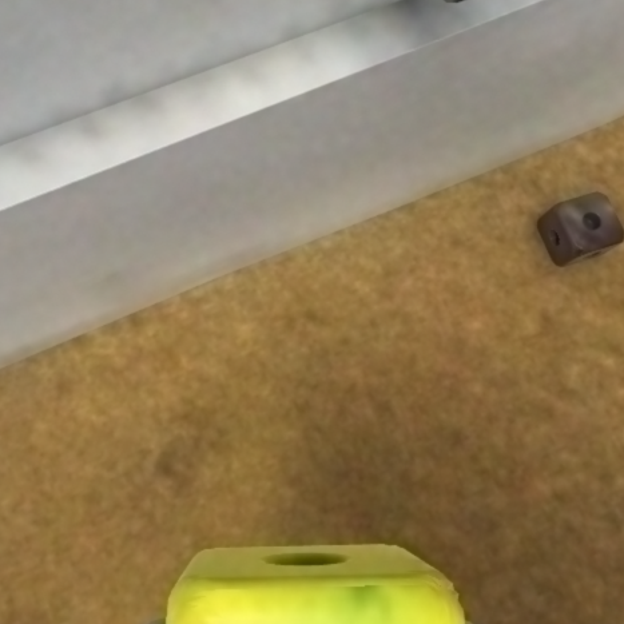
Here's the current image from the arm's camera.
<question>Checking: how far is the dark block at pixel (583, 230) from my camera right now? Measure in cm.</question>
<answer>44.2 cm</answer>
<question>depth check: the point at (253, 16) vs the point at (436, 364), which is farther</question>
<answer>the point at (436, 364)</answer>
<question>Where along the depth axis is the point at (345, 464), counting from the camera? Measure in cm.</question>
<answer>43.8 cm</answer>
